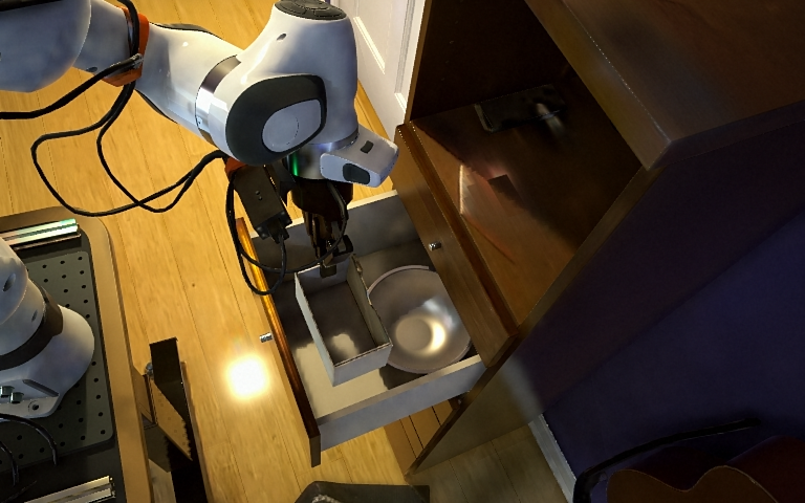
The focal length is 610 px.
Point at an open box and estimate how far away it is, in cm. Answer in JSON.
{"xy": [327, 303], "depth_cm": 86.8}
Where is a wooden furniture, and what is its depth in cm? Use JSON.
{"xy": [484, 323], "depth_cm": 80.1}
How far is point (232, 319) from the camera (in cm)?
186.0
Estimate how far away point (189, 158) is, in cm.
212.4
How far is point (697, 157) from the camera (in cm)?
44.6
